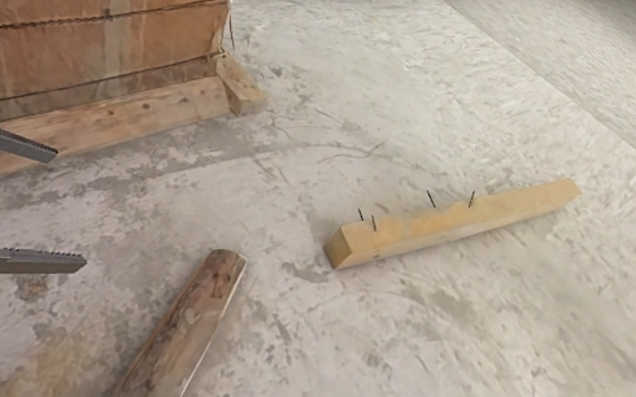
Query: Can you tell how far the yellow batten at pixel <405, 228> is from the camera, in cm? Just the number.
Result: 54.2
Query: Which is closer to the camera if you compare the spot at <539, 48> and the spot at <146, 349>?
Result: spot at <146, 349>
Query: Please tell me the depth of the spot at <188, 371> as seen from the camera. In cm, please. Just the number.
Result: 38.3
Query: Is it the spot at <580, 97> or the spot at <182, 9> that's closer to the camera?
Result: spot at <182, 9>
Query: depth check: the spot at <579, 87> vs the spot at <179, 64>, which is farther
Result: spot at <579, 87>
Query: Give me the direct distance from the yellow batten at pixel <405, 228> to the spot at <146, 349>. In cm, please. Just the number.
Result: 32.7
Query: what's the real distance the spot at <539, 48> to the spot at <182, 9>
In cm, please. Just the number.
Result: 139.0
